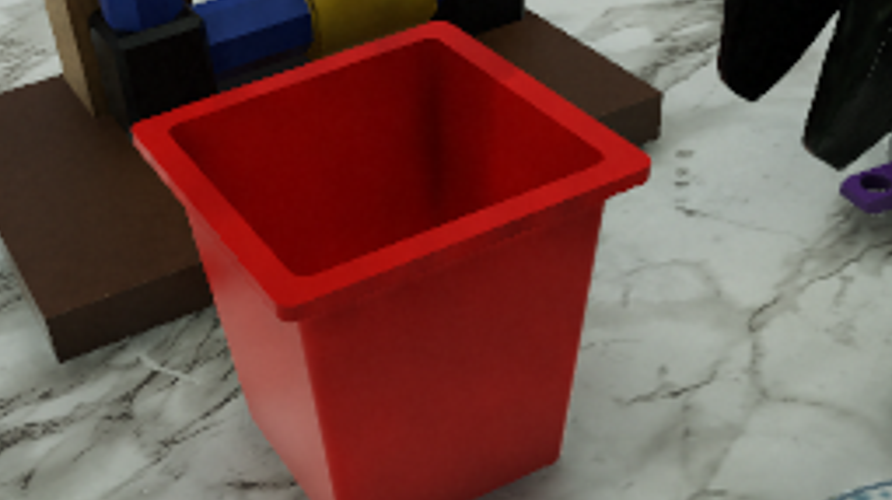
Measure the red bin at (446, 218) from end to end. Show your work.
Actual span ≈ 12.0 cm
Endpoints: (348, 49), (531, 475)
Span in the image = √((531 − 348)² + (475 − 49)²) = 464 px
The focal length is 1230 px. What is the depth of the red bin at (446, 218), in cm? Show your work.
Distance = focal length × actual span / span in the image = 1230 × 12.0 / 464 = 31.8 cm
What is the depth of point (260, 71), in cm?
47.3
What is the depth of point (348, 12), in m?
0.444
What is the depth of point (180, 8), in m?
0.427
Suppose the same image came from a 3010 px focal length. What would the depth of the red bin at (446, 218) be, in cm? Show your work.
Distance = focal length × actual span / span in the image = 3010 × 12.0 / 464 = 77.8 cm
